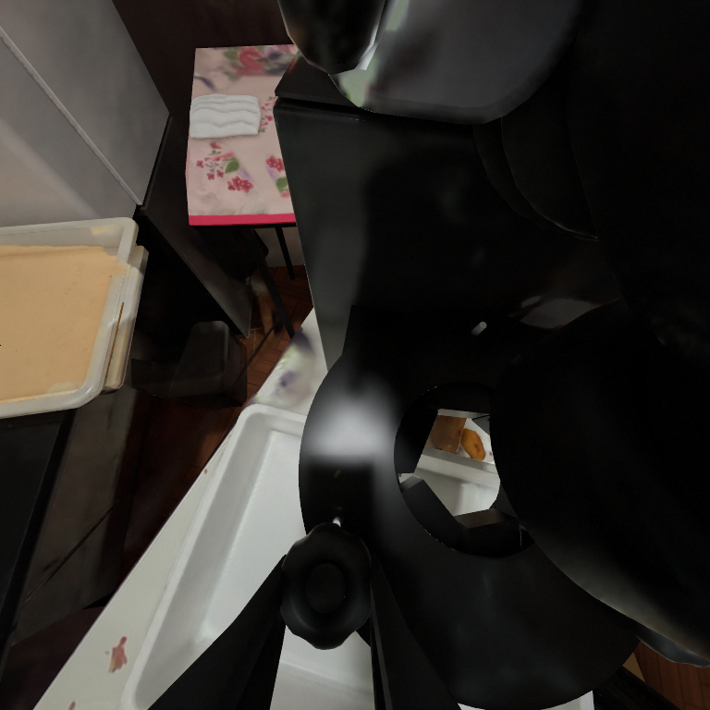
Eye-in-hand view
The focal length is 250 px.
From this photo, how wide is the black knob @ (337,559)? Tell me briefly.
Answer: 3.1cm or so.
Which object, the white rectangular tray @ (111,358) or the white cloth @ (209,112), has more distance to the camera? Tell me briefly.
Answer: Farther: the white cloth
